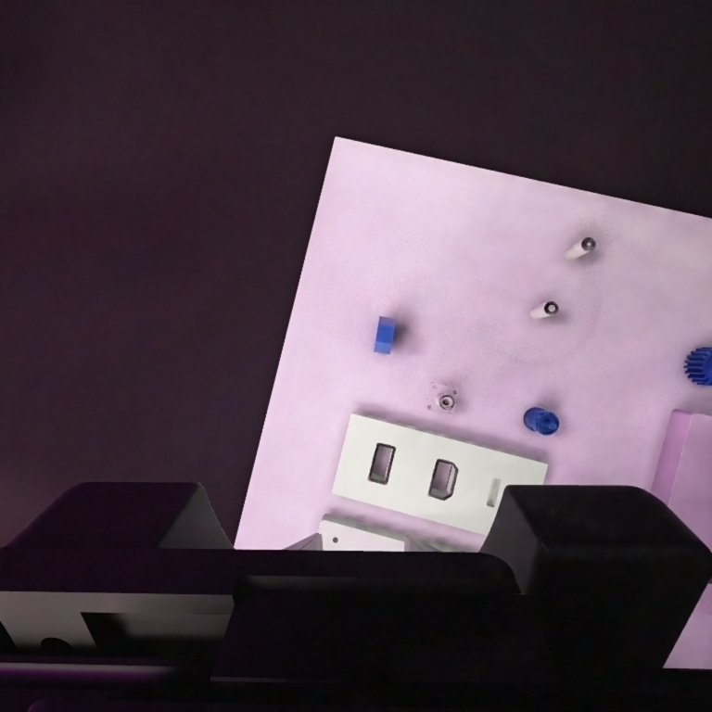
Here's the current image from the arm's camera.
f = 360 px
To be level with point (468,505), the gripper must still advance 5.3 cm.
The horizontal and vertical correction to target point (539,255) is 10.3 cm to the right and 10.1 cm up.
The fingertips would draw even with point (539,255) after a forward move of 11.7 cm.
Point (199,322) lies ahead of the gripper tips, along the gripper axis, by 11.2 cm.
Measured sideways from the fingers, the position of point (199,322) is 10.7 cm to the left.
The lateral shift required before the jaws line up with point (468,505) is 6.1 cm to the right.
